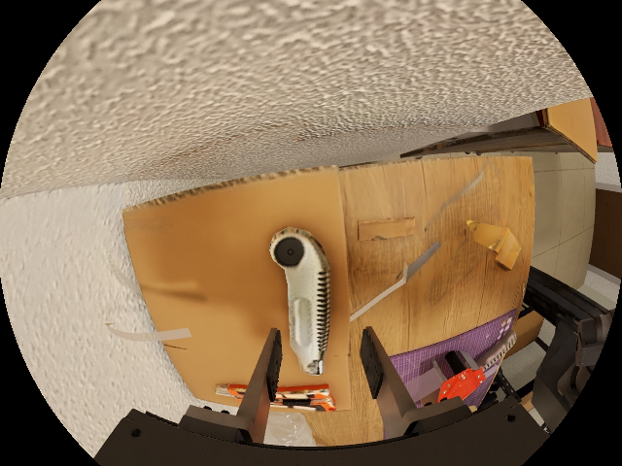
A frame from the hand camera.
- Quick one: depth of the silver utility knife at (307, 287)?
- 0.169 meters or so.
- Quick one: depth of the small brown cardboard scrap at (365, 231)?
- 0.258 meters or so.
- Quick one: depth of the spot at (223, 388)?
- 0.219 meters or so.
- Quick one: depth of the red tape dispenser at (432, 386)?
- 0.264 meters or so.
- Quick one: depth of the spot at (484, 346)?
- 0.293 meters or so.
